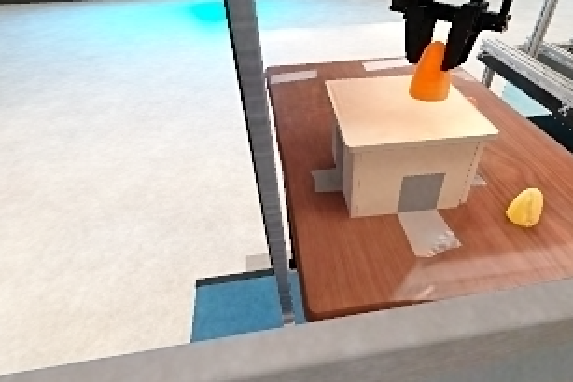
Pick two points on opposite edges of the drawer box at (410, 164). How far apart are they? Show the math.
Real size ≈ 19.3 cm
Opposite edges: (332, 146), (486, 183)
Size in the image = √((486 − 332)² + (183 − 146)²) = 158 px
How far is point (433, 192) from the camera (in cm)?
36.9
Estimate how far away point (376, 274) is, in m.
0.321
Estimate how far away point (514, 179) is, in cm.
42.5
